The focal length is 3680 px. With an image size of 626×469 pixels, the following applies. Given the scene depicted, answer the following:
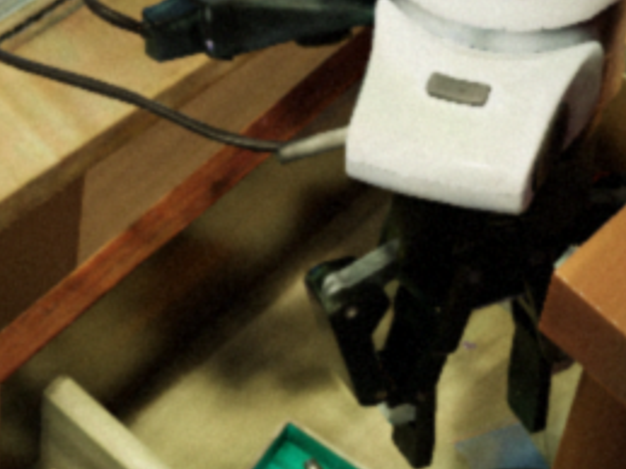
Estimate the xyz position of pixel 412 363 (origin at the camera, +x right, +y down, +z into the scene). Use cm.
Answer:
(3.7, 4.8, 137.9)

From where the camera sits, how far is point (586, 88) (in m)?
1.262

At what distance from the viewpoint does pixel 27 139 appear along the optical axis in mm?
1906

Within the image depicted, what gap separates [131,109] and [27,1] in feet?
0.258

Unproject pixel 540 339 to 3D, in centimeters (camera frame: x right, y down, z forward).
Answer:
(8.5, 4.0, 138.9)

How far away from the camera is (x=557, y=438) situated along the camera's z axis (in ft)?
5.150

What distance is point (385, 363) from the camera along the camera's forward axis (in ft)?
4.502

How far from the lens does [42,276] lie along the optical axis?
2.038 meters

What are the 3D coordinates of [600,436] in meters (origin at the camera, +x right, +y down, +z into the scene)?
(0.083, 0.058, 1.070)

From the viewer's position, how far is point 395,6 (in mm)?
1268

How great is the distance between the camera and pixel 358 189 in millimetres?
1616

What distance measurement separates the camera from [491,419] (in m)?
1.572

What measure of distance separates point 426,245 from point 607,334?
12.12 inches

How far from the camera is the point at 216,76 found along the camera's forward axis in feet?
6.444
